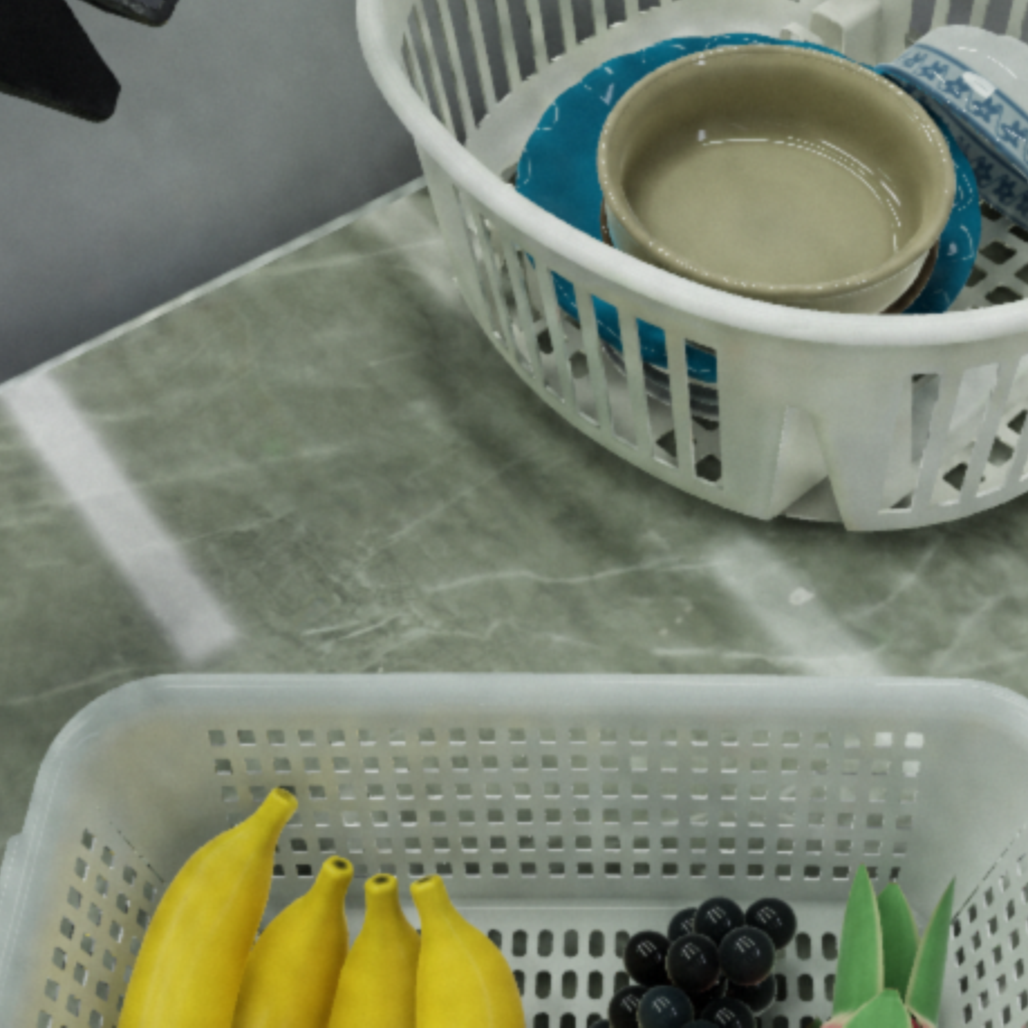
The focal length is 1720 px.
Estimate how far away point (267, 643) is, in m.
0.736
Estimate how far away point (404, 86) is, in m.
0.704
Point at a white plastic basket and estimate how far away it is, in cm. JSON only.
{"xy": [991, 731], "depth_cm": 58.0}
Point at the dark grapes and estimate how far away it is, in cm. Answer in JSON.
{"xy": [722, 970], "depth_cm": 57.2}
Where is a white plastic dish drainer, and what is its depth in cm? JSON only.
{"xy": [856, 460], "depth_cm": 69.2}
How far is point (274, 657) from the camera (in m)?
0.731
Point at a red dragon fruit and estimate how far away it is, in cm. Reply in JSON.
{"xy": [865, 993], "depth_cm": 56.2}
